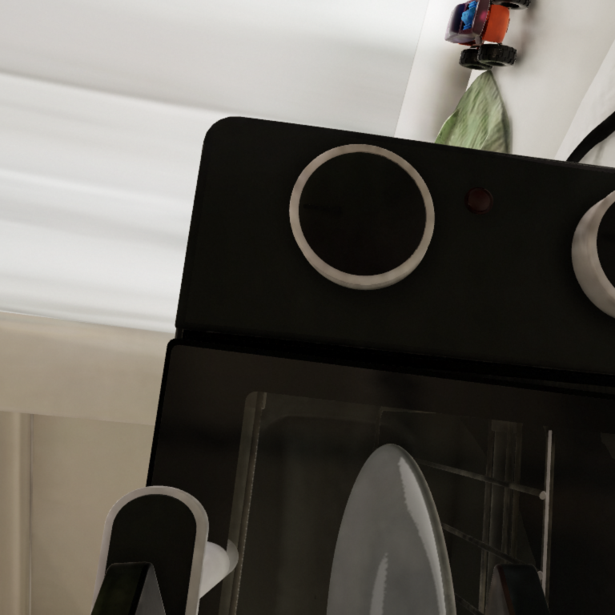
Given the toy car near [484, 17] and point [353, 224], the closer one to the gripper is point [353, 224].
